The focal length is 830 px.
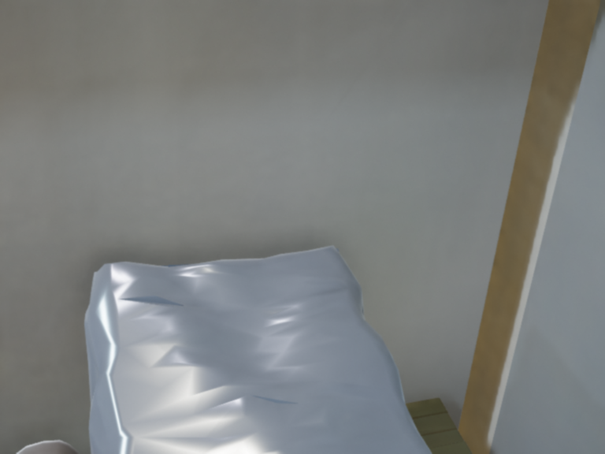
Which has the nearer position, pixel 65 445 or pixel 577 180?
pixel 65 445

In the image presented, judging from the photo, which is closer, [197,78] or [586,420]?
[197,78]

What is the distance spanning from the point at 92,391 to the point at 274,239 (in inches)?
5.42

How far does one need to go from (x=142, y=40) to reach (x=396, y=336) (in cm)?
24.9

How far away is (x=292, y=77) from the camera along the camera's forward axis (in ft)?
1.350

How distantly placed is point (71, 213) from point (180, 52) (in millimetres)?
97

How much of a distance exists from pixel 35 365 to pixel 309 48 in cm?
22.4

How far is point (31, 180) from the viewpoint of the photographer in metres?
0.396

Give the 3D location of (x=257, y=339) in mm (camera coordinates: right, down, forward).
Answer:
(-19, 49, 360)

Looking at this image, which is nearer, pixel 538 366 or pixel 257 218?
pixel 257 218

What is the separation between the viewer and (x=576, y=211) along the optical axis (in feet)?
1.568

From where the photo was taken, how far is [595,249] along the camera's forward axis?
463mm

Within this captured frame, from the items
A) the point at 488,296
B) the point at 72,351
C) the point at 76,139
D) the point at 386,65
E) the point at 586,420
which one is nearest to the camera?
the point at 76,139

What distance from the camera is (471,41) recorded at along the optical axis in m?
0.433

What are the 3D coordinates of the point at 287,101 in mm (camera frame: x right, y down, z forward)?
(-7, -63, 417)

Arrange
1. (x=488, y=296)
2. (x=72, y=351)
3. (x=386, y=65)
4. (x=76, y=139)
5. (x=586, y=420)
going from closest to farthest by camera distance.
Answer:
(x=76, y=139) < (x=386, y=65) < (x=72, y=351) < (x=586, y=420) < (x=488, y=296)

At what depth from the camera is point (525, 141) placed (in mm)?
528

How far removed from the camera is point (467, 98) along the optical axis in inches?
17.70

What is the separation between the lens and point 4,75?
36.8 cm

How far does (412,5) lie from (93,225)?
194 mm

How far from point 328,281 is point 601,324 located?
0.171m

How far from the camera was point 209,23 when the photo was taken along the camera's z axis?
385 millimetres

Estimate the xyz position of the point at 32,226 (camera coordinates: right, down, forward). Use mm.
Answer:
(-133, 0, 408)
